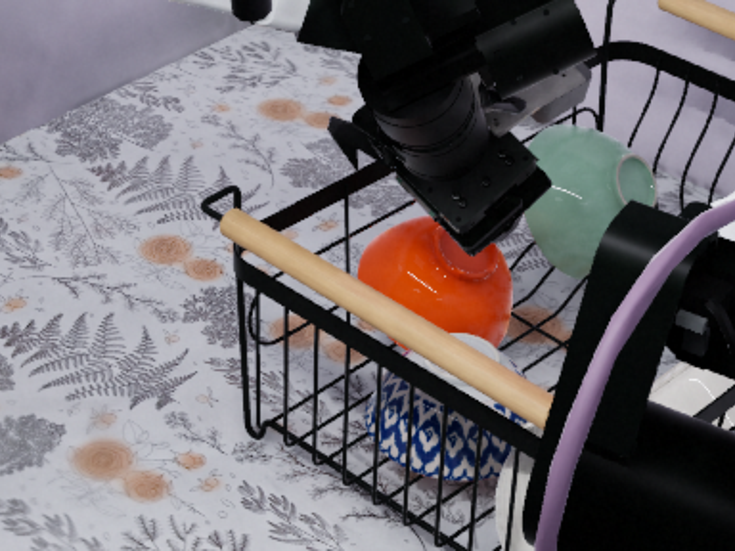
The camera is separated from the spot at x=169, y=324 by 1.31 meters.
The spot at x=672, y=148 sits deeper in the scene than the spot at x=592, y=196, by 0.21 meters.
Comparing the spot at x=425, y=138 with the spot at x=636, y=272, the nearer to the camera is the spot at x=636, y=272.
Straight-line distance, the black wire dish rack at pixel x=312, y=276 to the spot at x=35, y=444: 0.28 meters.
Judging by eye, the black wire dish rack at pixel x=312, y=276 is 1.02 meters from the camera.
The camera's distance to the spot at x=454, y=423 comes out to 1.13 meters.
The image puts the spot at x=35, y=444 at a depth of 1.19 meters.
